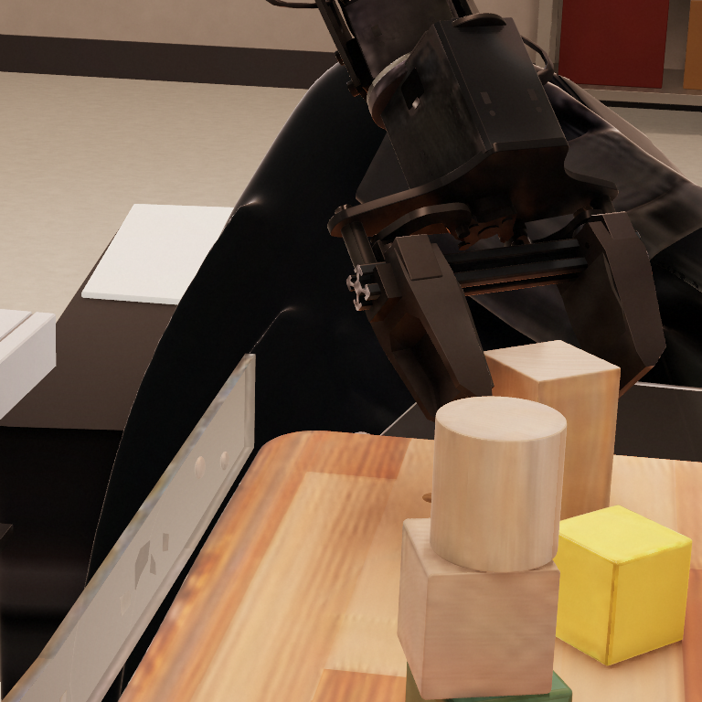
Checking: how far is the wooden cylinder at (491,479) from my camera right now?
approximately 362mm

Checking: how far is pixel (343,227) from my camera right now?
approximately 502mm

Checking: how far is the wooden cube at (483,616) from my camera right now?
approximately 372mm

Checking: how far is pixel (68,334) from my camera right now?
approximately 883mm

Checking: how far is pixel (349,532) from my camera right now?
approximately 531mm

Checking: how far is pixel (196,596) from my camera right now?
approximately 486mm

Depth estimate for pixel (183,238), please.
approximately 1062mm

From the camera, how far is pixel (101,355)?
approximately 853mm

